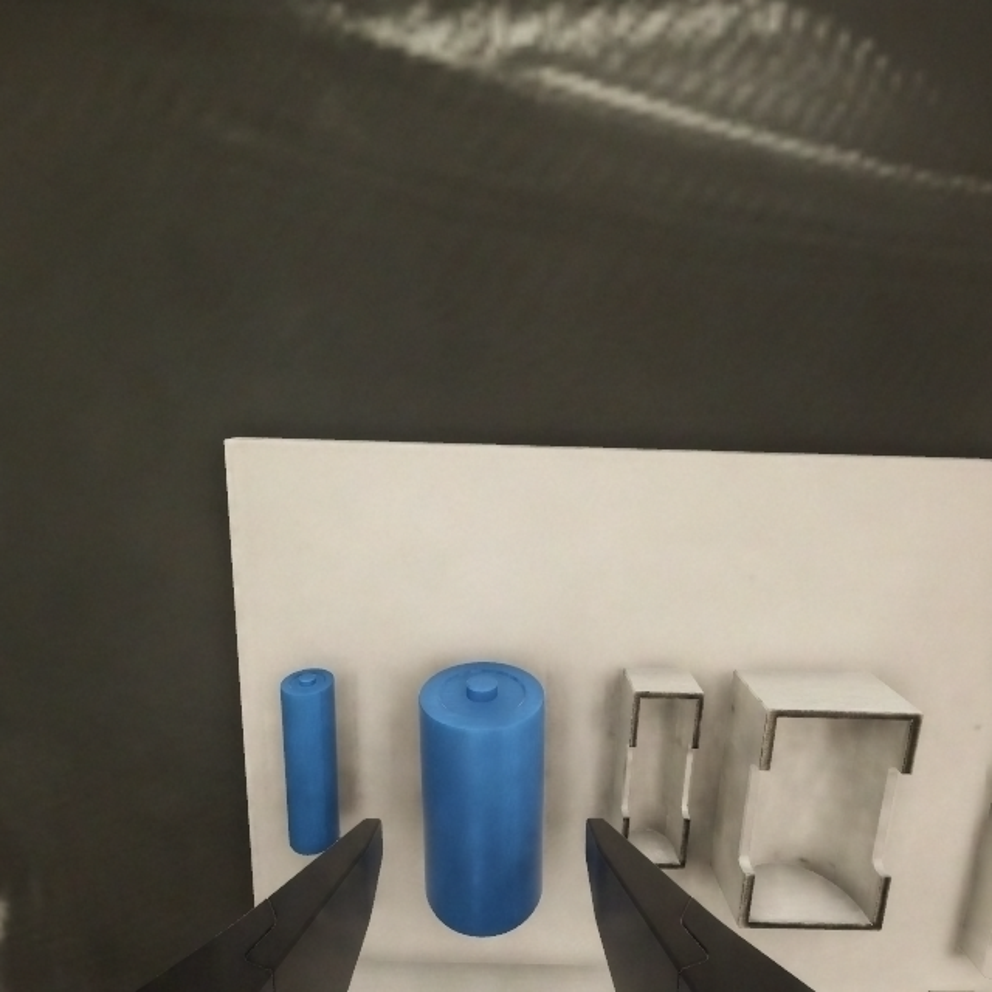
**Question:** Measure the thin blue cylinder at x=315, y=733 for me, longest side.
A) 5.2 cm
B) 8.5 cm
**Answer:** A

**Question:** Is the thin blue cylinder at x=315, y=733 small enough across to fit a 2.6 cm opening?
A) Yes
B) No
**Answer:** A

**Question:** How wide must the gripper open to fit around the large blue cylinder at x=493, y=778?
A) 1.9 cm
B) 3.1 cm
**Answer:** B

